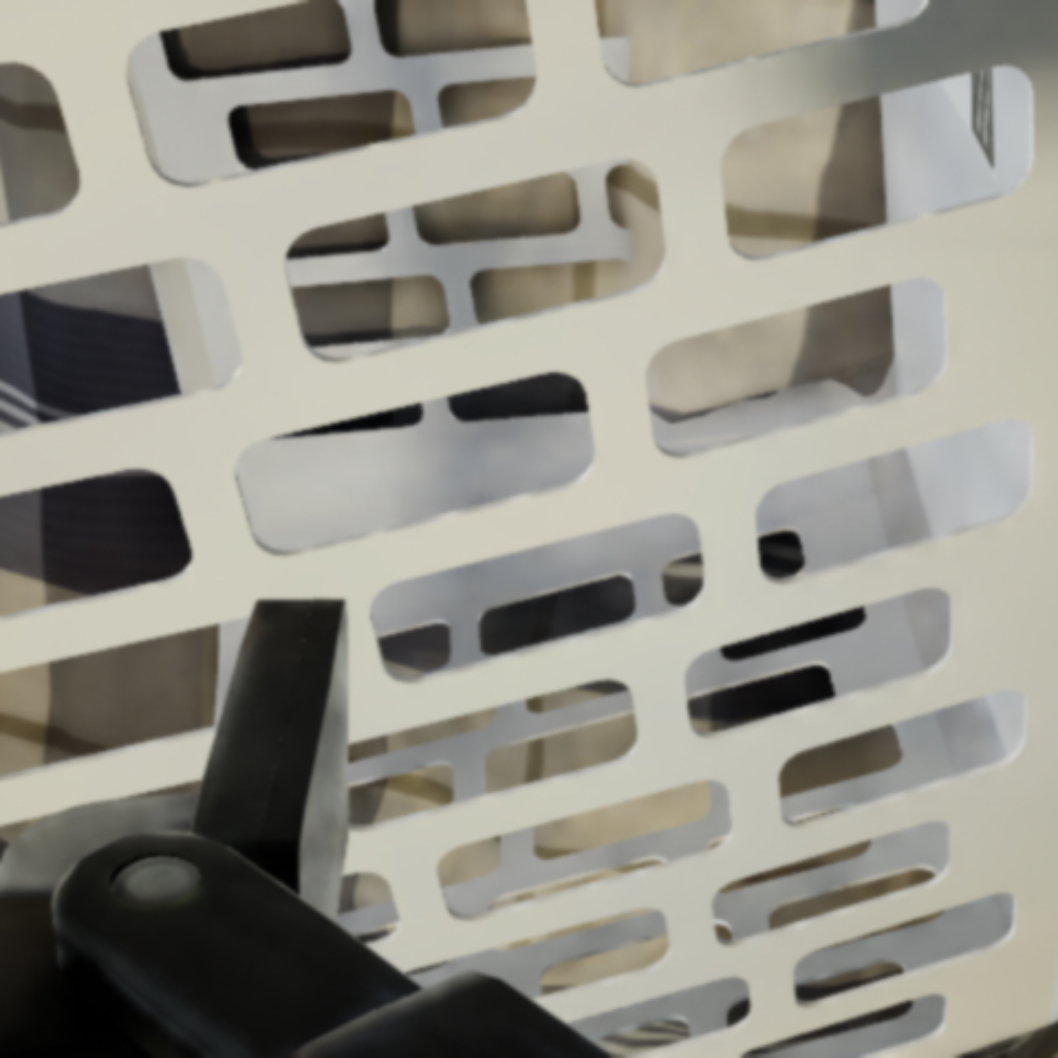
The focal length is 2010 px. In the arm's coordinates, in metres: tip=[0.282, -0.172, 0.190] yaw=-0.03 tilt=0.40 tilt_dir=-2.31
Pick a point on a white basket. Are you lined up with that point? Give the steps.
White basket: pixel (1039, 274)
Going straight down, the gripper lands: above the image
Error right in the image ≈ 0.016 m
Error up in the image ≈ -0.061 m
Image right, in the arm's axes = (cos(yaw), sin(yaw)) = (cos(-0.03), sin(-0.03)) = (1.000, -0.030)
Image up, in the arm's axes = (-sin(yaw), cos(yaw)) = (0.030, 1.000)
Move = error right × image right + error up × image up = 0.016 × (1.000, -0.030) + (-0.061) × (0.030, 1.000) = (0.014, -0.061) m
Target = tip + move = (0.282, -0.172) + (0.014, -0.061) = (0.296, -0.233) m
Distance to move = √(0.014² + (-0.061)²) = 0.063 m
Lined up (within 0.02 m)? 0.063 ≥ 0.02, so no
